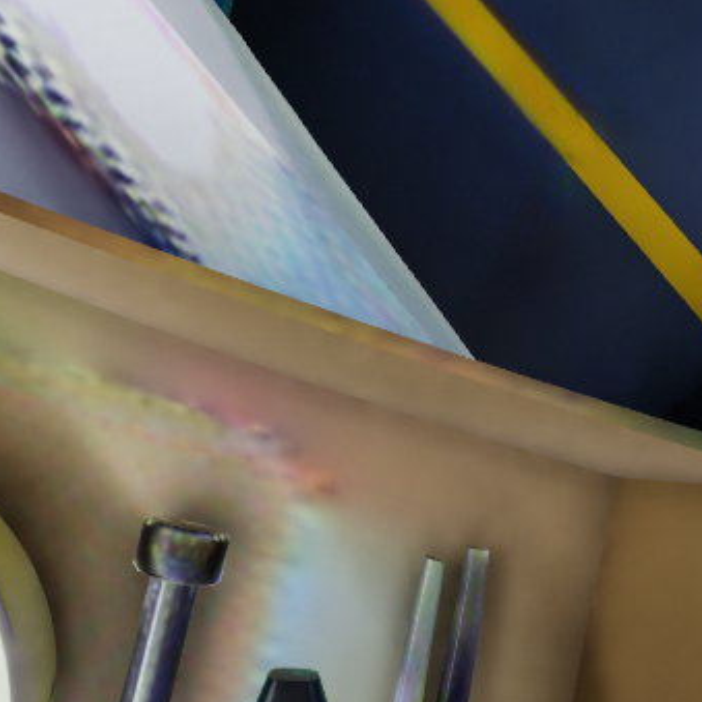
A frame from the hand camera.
Find the depth of the point at (104, 264). Use inches. No need to be exact. 4 inches
Find the depth of the point at (674, 251). Use inches. No need to be exact. 40 inches
Find the depth of the point at (589, 655). Use inches. No need to be exact. 6 inches
Find the depth of the point at (657, 601). Use inches. No need to be exact. 6 inches
Find the depth of the point at (185, 143). Use inches. No need to be exact. 7 inches
Find the depth of the point at (500, 257). Use inches. No need to be exact. 40 inches
